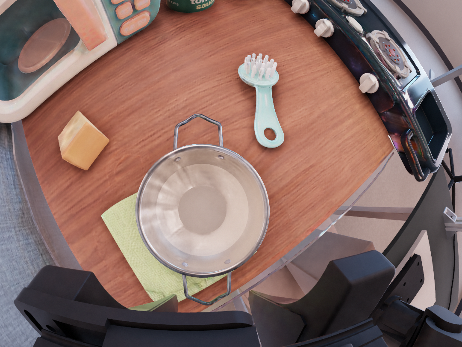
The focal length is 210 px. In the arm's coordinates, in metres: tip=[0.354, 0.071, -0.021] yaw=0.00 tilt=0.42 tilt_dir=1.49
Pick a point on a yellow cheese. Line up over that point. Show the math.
Yellow cheese: at (88, 141)
Where the gripper would land: (210, 282)
Error right in the image ≈ -0.104 m
Error up in the image ≈ 0.128 m
Image right, in the arm's axes = (cos(yaw), sin(yaw)) = (cos(0.00), sin(0.00)) = (1.000, 0.000)
Image up, in the arm's axes = (-sin(yaw), cos(yaw)) = (0.000, 1.000)
Move = error right · image right + error up · image up = -0.104 · (1.000, 0.000) + 0.128 · (0.000, 1.000) = (-0.104, 0.128) m
Goal = tip + move = (0.354, 0.071) + (-0.104, 0.128) = (0.250, 0.199) m
Distance to move = √((-0.104)² + 0.128²) = 0.165 m
Lined up already (within 0.02 m)? 0.165 ≥ 0.02, so no
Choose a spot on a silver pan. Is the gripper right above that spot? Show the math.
Silver pan: at (184, 195)
Where the gripper would land: (210, 282)
Error right in the image ≈ -0.019 m
Error up in the image ≈ 0.079 m
Image right, in the arm's axes = (cos(yaw), sin(yaw)) = (cos(0.00), sin(0.00)) = (1.000, 0.000)
Image up, in the arm's axes = (-sin(yaw), cos(yaw)) = (0.000, 1.000)
Move = error right · image right + error up · image up = -0.019 · (1.000, 0.000) + 0.079 · (0.000, 1.000) = (-0.019, 0.079) m
Goal = tip + move = (0.354, 0.071) + (-0.019, 0.079) = (0.335, 0.150) m
Distance to move = √((-0.019)² + 0.079²) = 0.081 m
Lined up (within 0.02 m)? 0.081 ≥ 0.02, so no
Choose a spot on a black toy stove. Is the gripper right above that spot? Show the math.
Black toy stove: at (349, 22)
Where the gripper would land: (210, 282)
Error right in the image ≈ 0.181 m
Error up in the image ≈ 0.286 m
Image right, in the arm's axes = (cos(yaw), sin(yaw)) = (cos(0.00), sin(0.00)) = (1.000, 0.000)
Image up, in the arm's axes = (-sin(yaw), cos(yaw)) = (0.000, 1.000)
Move = error right · image right + error up · image up = 0.181 · (1.000, 0.000) + 0.286 · (0.000, 1.000) = (0.181, 0.286) m
Goal = tip + move = (0.354, 0.071) + (0.181, 0.286) = (0.535, 0.357) m
Distance to move = √(0.181² + 0.286²) = 0.338 m
Lined up (within 0.02 m)? 0.338 ≥ 0.02, so no
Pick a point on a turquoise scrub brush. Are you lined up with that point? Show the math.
Turquoise scrub brush: at (264, 76)
Where the gripper would land: (210, 282)
Error right in the image ≈ 0.056 m
Error up in the image ≈ 0.187 m
Image right, in the arm's axes = (cos(yaw), sin(yaw)) = (cos(0.00), sin(0.00)) = (1.000, 0.000)
Image up, in the arm's axes = (-sin(yaw), cos(yaw)) = (0.000, 1.000)
Move = error right · image right + error up · image up = 0.056 · (1.000, 0.000) + 0.187 · (0.000, 1.000) = (0.056, 0.187) m
Goal = tip + move = (0.354, 0.071) + (0.056, 0.187) = (0.410, 0.258) m
Distance to move = √(0.056² + 0.187²) = 0.195 m
Lined up (within 0.02 m)? 0.195 ≥ 0.02, so no
